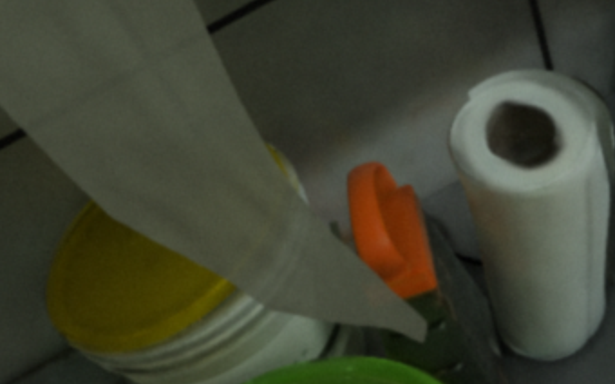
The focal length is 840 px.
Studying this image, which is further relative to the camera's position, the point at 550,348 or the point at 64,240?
the point at 64,240

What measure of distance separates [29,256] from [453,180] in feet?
1.229

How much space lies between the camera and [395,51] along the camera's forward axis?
0.692m

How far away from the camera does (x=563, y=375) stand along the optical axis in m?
0.604

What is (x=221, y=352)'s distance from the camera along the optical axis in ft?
1.804

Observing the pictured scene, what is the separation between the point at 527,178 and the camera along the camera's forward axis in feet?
1.472

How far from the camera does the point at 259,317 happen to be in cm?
55.3

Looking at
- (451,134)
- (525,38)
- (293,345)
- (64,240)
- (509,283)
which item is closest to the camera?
(451,134)

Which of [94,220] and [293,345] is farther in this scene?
[94,220]

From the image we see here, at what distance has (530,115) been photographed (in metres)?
0.493

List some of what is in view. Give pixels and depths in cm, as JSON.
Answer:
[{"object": "white paper towel roll", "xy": [532, 203], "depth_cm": 45.4}]

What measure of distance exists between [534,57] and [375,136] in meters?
0.161

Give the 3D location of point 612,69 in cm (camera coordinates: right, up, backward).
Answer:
(28.9, 11.7, -78.0)

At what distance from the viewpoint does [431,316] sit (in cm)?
53.0

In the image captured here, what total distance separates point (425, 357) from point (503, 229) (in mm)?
119

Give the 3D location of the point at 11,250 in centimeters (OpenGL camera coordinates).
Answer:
(-22.7, -4.6, -68.3)

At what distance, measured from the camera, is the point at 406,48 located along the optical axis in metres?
0.693

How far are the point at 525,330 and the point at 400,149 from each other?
229mm
